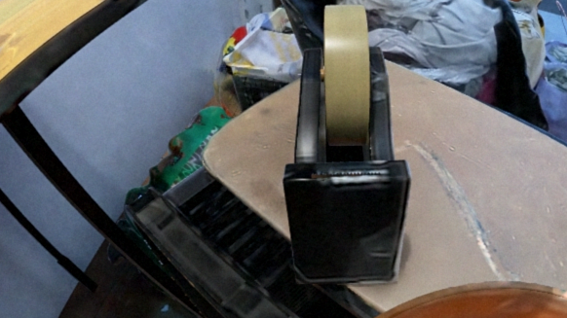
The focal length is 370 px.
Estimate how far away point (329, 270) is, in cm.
20.0
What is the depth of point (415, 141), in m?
0.29
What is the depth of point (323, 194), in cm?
16.4
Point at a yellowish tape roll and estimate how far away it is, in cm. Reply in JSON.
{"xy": [354, 35], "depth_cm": 18.5}
